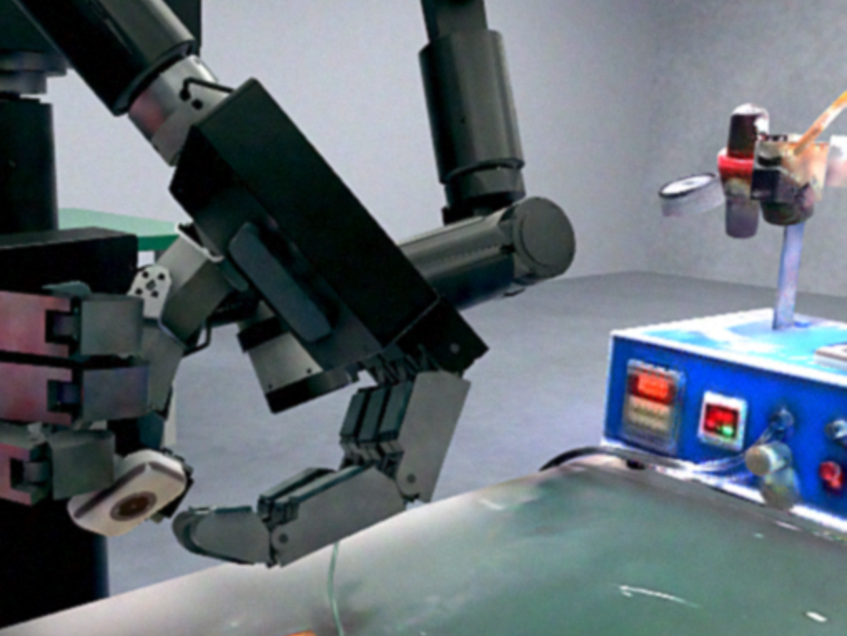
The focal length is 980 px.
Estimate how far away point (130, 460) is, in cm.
46.2
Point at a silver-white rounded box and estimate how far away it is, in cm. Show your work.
Position in the image: (137, 498)
Edges: (81, 527), (173, 461)
Apparent size = sqrt((173 - 81)^2 + (527 - 461)^2) = 113 px
Real size ≈ 5.3 cm
Distance from the camera = focal length * real size / apparent size = 980 * 5.3 / 113 = 46.0 cm
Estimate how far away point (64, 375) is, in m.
0.435
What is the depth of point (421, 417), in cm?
41.1
